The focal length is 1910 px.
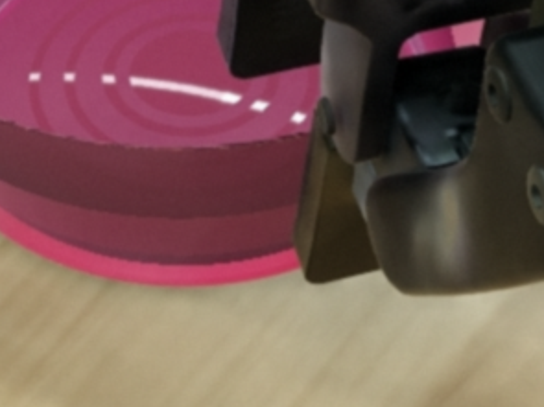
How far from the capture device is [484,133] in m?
0.166

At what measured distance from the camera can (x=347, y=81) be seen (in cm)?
20.8

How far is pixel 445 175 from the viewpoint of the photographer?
0.181 metres

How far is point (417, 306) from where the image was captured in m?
0.315

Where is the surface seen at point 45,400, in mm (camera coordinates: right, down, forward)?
(-36, 31, 302)

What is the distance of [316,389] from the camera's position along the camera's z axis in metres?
0.304

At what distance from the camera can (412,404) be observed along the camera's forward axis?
11.88 inches

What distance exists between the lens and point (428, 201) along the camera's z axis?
0.612ft

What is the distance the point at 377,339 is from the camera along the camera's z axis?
1.018 feet

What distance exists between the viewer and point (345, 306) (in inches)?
12.40
